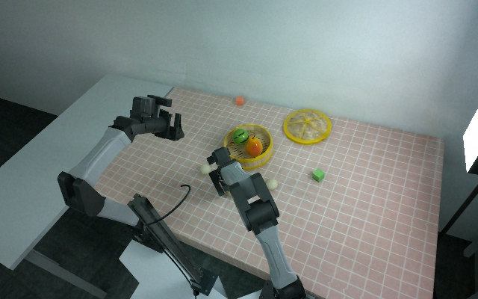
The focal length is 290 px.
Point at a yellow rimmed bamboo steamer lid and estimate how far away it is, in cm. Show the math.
Location: (312, 131)
Edges: (283, 127), (331, 127)
Size in pixels = 331 − 283 = 48 px
Actual size ≈ 21.7 cm
Depth = focal length × actual size ÷ size in pixels = 290 × 21.7 ÷ 48 = 131.1 cm
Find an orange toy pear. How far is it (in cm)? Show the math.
Location: (256, 149)
Edges: (247, 140), (260, 153)
Size in pixels = √((260 − 247)² + (153 − 140)²) = 18 px
Actual size ≈ 8.0 cm
Depth = focal length × actual size ÷ size in pixels = 290 × 8.0 ÷ 18 = 128.9 cm
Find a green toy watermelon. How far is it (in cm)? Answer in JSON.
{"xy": [238, 134], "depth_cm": 130.5}
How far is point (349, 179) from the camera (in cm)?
118.1
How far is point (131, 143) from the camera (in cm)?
151.9
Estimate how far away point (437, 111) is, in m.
1.169
